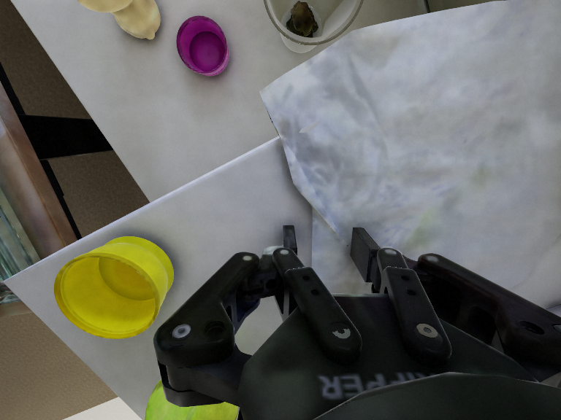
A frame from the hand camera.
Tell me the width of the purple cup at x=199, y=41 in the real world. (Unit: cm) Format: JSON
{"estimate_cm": 5.9}

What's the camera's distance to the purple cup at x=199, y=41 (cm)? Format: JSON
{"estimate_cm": 31.3}

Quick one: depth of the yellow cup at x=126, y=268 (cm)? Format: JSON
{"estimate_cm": 17.2}

